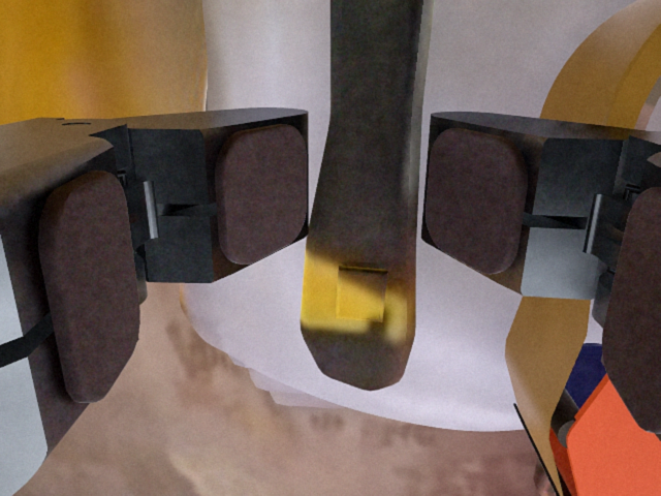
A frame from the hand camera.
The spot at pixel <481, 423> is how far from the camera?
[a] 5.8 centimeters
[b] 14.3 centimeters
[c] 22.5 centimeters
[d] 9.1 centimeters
[c] 22.5 centimeters
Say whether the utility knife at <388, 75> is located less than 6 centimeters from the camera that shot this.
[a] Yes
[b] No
[b] No
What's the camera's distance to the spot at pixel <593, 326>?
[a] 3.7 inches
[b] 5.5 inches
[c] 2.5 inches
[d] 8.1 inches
[d] 8.1 inches
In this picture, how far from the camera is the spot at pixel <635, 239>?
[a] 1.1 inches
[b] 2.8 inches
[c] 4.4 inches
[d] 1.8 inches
[b] 2.8 inches
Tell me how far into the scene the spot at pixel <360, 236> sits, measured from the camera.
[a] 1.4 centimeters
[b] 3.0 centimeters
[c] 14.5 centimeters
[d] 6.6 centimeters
[c] 14.5 centimeters
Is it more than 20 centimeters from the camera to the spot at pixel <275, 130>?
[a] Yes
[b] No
[b] No
